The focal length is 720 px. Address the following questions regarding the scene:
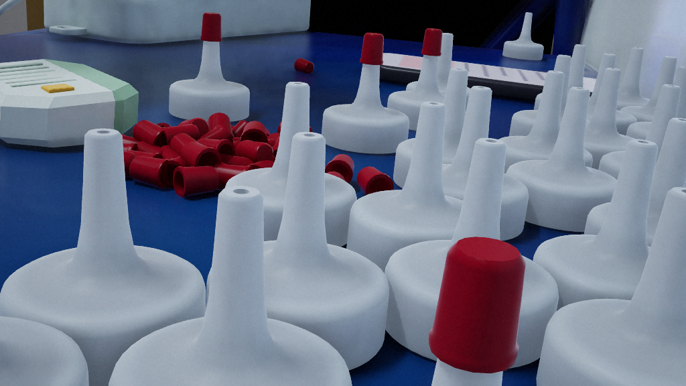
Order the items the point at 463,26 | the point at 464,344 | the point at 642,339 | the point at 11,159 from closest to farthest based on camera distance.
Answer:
1. the point at 464,344
2. the point at 642,339
3. the point at 11,159
4. the point at 463,26

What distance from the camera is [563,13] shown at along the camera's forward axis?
0.63 m

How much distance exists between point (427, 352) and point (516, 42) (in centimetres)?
50.2

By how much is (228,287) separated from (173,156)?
125 millimetres

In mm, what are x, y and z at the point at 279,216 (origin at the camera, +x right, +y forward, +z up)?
(-14, 160, -5)

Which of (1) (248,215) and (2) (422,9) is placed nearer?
(1) (248,215)

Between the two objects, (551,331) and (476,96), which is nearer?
(551,331)

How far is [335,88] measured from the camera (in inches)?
15.02

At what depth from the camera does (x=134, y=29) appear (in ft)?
1.55

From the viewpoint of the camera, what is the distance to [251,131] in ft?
0.71

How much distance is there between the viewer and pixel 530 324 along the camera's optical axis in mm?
122

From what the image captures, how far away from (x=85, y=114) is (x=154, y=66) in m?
0.18

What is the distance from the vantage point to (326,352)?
0.10 meters

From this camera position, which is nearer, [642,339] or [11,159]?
[642,339]

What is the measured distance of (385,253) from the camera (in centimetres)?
15.3

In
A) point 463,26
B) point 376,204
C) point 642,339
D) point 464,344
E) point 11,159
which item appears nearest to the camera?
point 464,344

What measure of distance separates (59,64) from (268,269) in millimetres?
181

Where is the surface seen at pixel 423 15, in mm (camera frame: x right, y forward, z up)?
(82, 730, 180)

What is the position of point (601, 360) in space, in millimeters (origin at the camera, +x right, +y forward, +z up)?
(38, 106, -24)

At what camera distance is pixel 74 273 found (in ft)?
0.37

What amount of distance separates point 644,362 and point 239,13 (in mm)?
500

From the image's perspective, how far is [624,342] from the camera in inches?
4.29

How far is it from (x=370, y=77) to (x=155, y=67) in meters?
0.18
